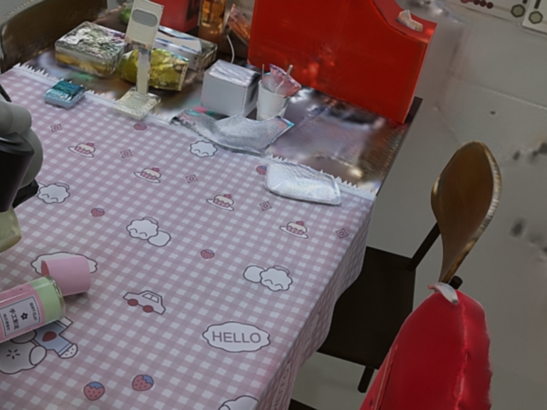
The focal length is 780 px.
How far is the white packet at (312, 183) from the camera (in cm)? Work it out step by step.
True span ≈ 14.9 cm
Endpoints: (265, 174), (338, 189)
Span in pixels = sqrt((338 - 265)^2 + (189 - 174)^2) = 75 px
Depth = focal length * true span / span in pixels = 780 * 14.9 / 75 = 155.0 cm
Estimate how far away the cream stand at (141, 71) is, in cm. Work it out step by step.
True span ≈ 24.6 cm
Endpoints: (134, 118), (153, 2)
Span in pixels = sqrt((153 - 134)^2 + (118 - 2)^2) = 118 px
Depth = focal length * true span / span in pixels = 780 * 24.6 / 118 = 162.6 cm
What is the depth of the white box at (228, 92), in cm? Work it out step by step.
True span ≈ 11.4 cm
Endpoints: (222, 113), (238, 65)
Span in pixels = sqrt((238 - 222)^2 + (113 - 65)^2) = 51 px
Depth = focal length * true span / span in pixels = 780 * 11.4 / 51 = 174.4 cm
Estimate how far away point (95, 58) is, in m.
1.785
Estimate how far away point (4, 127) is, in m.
0.680
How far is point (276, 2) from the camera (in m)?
1.862
